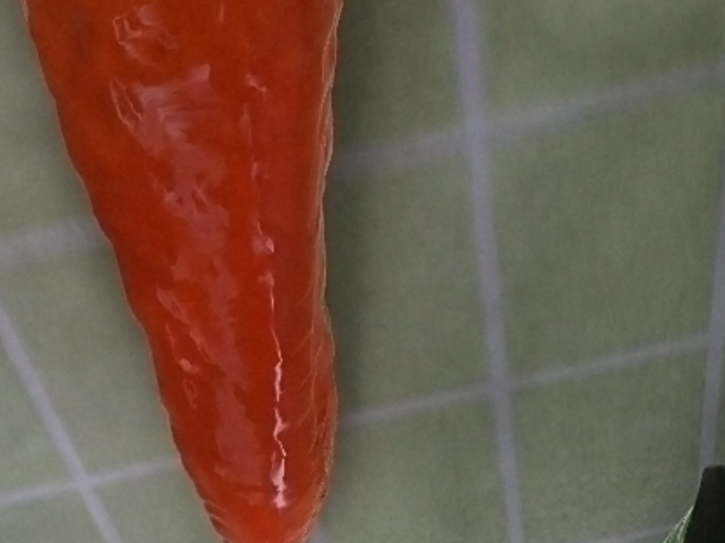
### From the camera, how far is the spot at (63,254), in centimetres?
approx. 12.5 centimetres

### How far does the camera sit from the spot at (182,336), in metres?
approx. 0.106 metres

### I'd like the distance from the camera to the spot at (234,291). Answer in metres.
approx. 0.101 metres

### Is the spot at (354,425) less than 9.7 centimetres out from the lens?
no

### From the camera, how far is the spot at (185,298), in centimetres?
approx. 10.2 centimetres

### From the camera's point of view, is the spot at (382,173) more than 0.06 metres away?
yes

